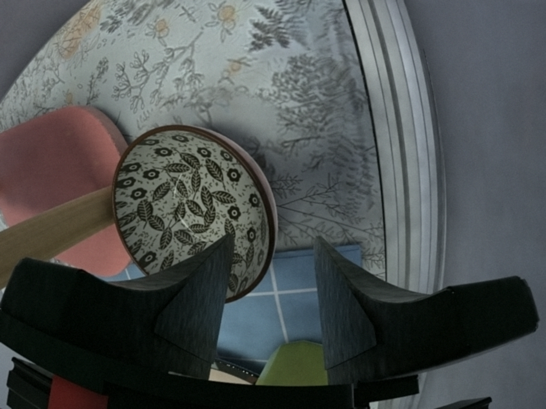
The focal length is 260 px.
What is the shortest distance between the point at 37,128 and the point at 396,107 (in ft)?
1.157

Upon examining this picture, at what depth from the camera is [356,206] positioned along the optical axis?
0.174 m

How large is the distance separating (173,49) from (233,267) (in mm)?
173

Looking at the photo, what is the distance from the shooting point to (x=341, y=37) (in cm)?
14.2

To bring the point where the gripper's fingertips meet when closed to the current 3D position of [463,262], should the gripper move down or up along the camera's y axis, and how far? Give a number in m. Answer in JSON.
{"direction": "down", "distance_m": 0.030}

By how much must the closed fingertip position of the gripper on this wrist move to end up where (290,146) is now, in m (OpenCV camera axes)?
(0.012, -0.053, 0.033)

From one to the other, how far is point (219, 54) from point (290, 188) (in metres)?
0.108

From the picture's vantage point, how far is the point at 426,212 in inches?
7.66

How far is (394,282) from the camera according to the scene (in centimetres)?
19.7

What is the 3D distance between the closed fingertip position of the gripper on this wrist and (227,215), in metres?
0.064

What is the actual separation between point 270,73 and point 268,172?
6.8cm

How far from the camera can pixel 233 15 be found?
0.152 metres

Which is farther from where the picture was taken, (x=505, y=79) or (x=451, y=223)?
(x=451, y=223)

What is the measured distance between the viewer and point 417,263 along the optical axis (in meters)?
0.187

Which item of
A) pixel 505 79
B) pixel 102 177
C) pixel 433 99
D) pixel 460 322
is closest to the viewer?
pixel 460 322

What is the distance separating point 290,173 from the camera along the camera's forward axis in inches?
7.02

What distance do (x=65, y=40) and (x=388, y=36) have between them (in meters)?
0.320

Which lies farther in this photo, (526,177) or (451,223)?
(451,223)

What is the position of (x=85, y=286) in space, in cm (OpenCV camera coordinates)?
(-3.0, 1.3, 3.3)

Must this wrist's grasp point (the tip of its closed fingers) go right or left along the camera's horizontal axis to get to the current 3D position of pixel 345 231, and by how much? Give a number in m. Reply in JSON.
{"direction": "right", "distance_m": 0.052}

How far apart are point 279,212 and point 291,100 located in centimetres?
7.8

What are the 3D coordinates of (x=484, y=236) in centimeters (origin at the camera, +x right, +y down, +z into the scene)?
(12.7, 1.9, 12.2)

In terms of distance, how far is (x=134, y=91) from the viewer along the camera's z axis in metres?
0.188

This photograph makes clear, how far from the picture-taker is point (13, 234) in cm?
9.7

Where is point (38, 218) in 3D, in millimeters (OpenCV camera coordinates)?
(-144, 8, 117)

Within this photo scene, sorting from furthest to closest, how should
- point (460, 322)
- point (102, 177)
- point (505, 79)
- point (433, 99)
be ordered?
point (102, 177) → point (433, 99) → point (505, 79) → point (460, 322)

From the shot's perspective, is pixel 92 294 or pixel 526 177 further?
pixel 526 177
